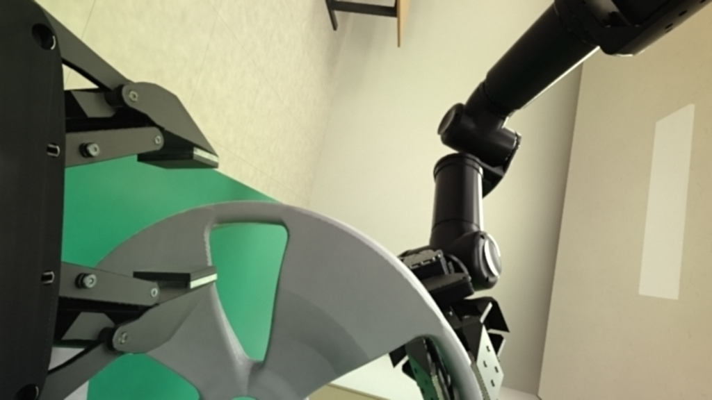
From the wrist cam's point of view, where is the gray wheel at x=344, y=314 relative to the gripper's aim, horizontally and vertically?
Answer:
6.1 cm right and 5.5 cm down, then it's aligned.
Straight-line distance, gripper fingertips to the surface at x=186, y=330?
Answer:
The surface at x=186, y=330 is 10.3 cm away.
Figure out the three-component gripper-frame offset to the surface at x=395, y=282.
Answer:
9.0 cm right, 3.6 cm down and 5.5 cm forward to get there.
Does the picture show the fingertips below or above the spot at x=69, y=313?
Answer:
The fingertips appear above the spot at x=69, y=313 in the picture.
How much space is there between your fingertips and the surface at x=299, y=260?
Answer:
My estimate: 7.0 cm.
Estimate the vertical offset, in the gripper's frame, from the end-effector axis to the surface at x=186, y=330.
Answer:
For the arm to point straight at the surface at x=186, y=330, its up/down shift in the gripper's frame is 7.1 cm down.
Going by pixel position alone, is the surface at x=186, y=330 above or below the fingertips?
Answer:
In the image, the surface at x=186, y=330 is below the fingertips.
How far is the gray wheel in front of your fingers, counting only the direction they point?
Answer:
The gray wheel is 5.5 cm ahead.
